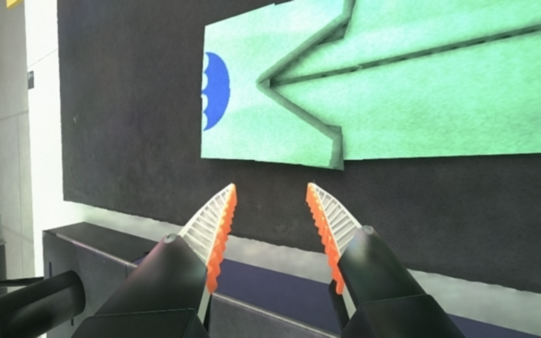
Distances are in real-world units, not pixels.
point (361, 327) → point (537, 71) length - 0.181 meters
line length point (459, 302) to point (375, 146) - 0.144 meters
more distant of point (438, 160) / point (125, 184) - point (125, 184)
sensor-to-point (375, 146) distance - 0.128 meters
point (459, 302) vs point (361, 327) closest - point (361, 327)
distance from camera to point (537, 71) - 0.096 meters
